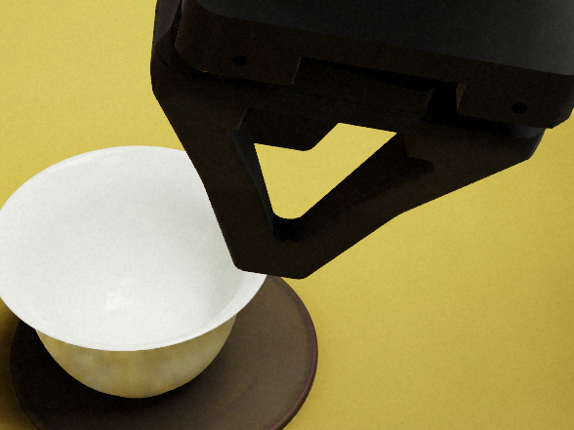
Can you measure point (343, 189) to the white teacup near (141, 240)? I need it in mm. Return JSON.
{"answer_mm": 327}
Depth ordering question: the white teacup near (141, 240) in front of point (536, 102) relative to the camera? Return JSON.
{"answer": false}
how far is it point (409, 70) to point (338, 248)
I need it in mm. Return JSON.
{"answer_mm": 87}
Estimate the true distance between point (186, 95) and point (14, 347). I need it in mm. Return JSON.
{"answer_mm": 382}
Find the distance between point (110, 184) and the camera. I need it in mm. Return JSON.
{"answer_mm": 745}
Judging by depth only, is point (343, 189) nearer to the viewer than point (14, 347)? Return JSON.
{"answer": true}
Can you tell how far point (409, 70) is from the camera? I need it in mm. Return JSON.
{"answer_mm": 362}
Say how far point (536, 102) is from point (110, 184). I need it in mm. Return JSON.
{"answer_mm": 390}
